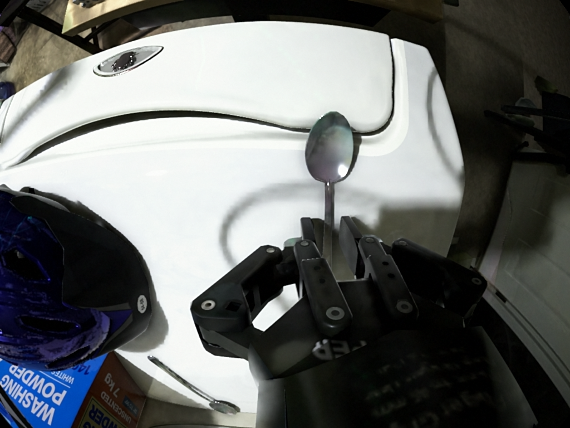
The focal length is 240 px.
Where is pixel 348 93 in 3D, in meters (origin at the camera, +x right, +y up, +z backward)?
(0.052, 0.097, -0.173)

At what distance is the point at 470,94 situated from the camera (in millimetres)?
916

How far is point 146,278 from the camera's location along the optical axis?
196 mm

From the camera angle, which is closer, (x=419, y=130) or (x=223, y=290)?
(x=223, y=290)

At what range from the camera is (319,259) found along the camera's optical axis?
0.104 metres

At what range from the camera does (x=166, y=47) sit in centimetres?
17.7

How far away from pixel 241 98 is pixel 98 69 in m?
0.185

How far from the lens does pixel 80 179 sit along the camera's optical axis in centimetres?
16.6

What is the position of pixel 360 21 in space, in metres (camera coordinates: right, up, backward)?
(0.164, 0.416, -0.383)

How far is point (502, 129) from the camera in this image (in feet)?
3.203

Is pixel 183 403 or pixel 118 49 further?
pixel 183 403

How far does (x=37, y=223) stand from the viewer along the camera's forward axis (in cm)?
12.0

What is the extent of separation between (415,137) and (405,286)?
0.484ft

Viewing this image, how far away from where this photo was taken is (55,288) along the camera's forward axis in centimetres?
11.9

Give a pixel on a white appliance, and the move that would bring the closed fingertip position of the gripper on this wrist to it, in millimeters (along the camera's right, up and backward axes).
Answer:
(300, 88), offset (-17, 110, 3)

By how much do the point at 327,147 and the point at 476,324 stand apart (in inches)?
69.17

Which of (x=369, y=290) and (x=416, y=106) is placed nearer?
(x=369, y=290)

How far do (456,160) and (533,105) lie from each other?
1491mm

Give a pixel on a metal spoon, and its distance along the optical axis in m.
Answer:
(328, 165), 0.170 m
